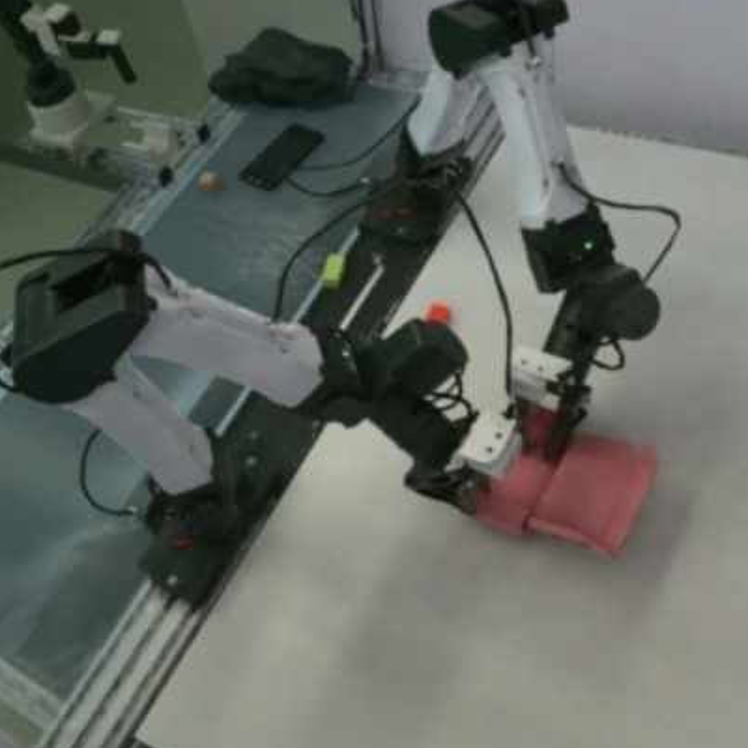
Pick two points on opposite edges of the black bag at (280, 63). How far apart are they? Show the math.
Physical size ~ 13.5 cm
Edge pixels: (278, 108), (282, 30)
Size in pixels = sqrt((282 - 278)**2 + (108 - 30)**2) = 78 px
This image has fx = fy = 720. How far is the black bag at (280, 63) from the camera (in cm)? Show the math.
Distance from the camera = focal length * physical size / size in pixels = 720 * 13.5 / 78 = 124.6 cm
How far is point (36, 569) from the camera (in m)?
0.914
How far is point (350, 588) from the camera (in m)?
0.833
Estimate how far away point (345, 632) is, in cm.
80.6
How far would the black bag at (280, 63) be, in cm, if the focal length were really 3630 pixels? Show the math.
Distance from the camera = focal length * physical size / size in pixels = 3630 * 13.5 / 78 = 628.3 cm
